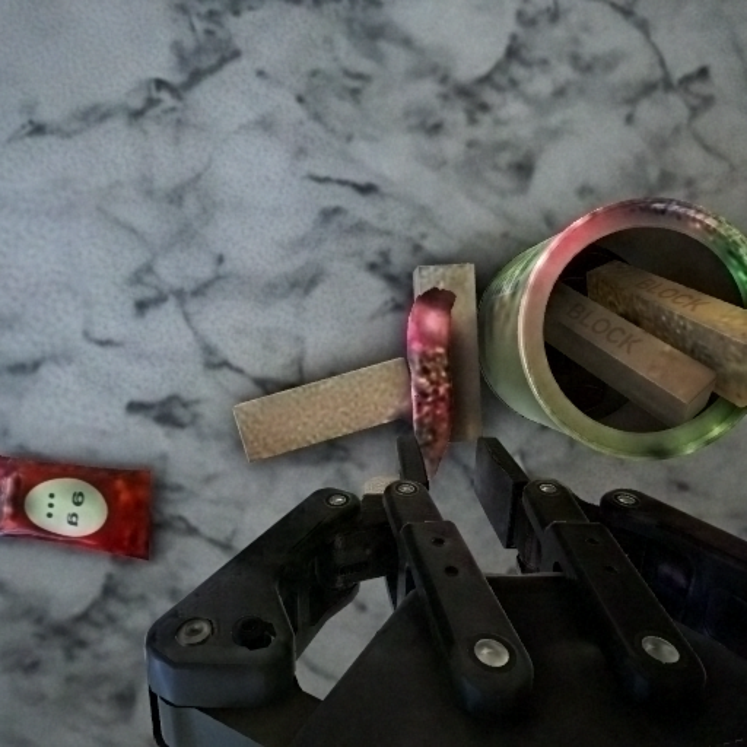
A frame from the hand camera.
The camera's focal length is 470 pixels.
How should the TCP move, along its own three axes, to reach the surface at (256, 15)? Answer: 74 mm to the left, 172 mm up, 82 mm forward.
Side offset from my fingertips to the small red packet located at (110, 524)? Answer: 138 mm to the left.
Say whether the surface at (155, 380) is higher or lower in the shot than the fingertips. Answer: Higher.
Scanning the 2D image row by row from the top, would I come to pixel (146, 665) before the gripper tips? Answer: No.
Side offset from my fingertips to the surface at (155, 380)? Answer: 121 mm to the left.
